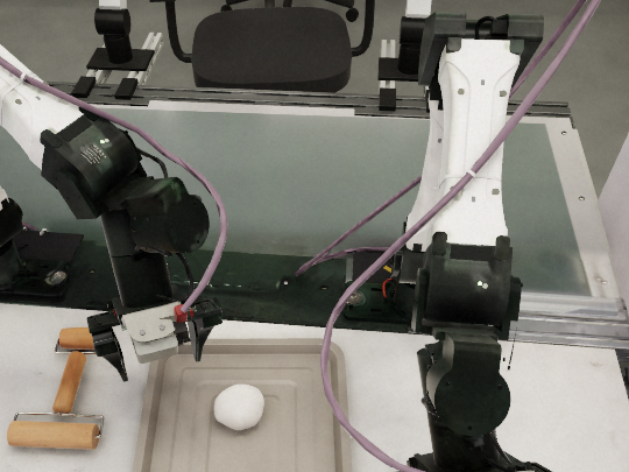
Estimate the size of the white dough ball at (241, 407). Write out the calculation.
Physical size ≈ 6.0 cm
Endpoints: (214, 407), (262, 407)
Apparent size = 262 - 214 = 48 px
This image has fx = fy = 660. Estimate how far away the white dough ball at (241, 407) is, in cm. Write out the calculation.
Depth = focal length · physical size / apparent size = 660 · 6.0 / 48 = 82.5 cm
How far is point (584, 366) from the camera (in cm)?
87.2
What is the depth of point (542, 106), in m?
1.26
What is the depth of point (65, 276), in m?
0.99
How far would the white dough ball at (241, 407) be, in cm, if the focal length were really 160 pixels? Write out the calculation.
Depth = focal length · physical size / apparent size = 160 · 6.0 / 48 = 20.0 cm
